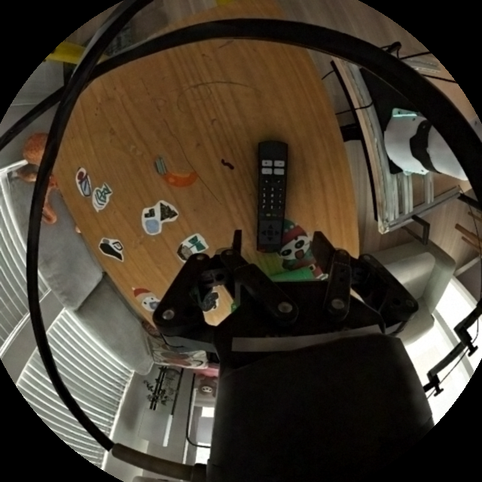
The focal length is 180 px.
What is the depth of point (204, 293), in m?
0.117
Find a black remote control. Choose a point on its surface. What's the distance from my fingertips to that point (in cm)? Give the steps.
Where the fingertips would meet: at (278, 235), depth ~ 16.6 cm
Black remote control: at (273, 231), depth ~ 25.1 cm
Forward = object depth - fingertip depth = 25.1 - 16.6 = 8.5 cm
Right of the fingertips ~ 0.9 cm
Down from the fingertips ~ -0.8 cm
Total distance = sqrt(forward**2 + right**2 + down**2) = sqrt(8.5**2 + 0.9**2 + (-0.8)**2) = 8.6 cm
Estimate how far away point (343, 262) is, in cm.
10.3
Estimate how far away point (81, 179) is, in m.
0.235
